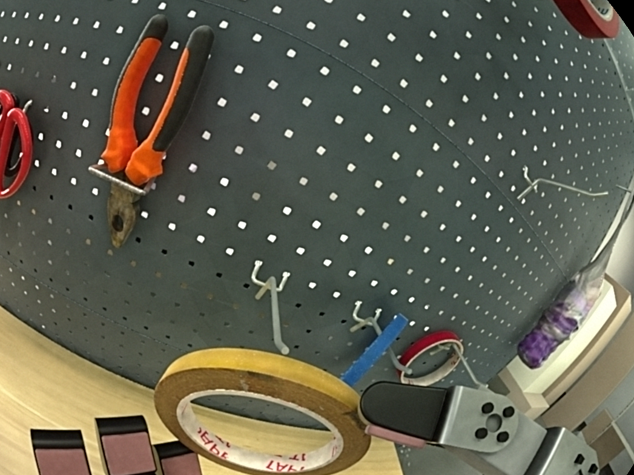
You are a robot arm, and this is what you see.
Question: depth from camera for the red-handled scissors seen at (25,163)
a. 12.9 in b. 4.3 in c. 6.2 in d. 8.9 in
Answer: b

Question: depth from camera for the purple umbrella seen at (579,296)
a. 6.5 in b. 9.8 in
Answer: b

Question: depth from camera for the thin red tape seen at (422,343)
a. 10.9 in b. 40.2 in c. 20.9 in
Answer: a

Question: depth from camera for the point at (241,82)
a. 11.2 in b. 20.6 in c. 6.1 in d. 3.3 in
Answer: c

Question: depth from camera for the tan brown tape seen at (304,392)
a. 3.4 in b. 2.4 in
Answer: a

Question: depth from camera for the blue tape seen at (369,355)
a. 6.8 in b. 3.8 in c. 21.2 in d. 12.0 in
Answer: a

